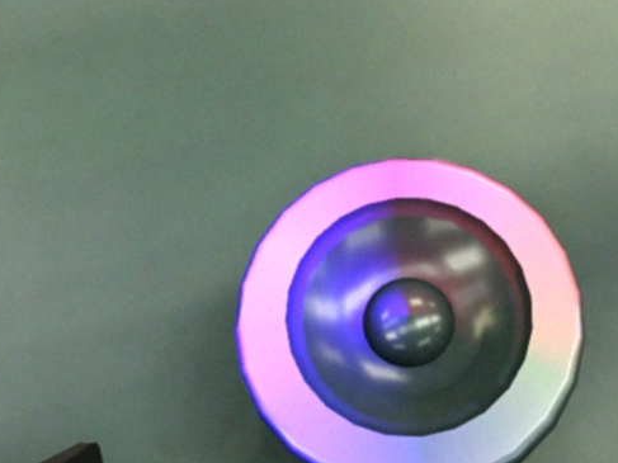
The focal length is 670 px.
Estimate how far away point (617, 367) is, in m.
0.167
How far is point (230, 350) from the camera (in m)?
0.172
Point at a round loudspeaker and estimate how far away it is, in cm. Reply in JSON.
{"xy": [475, 332], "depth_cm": 11.3}
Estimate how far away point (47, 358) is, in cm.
17.4
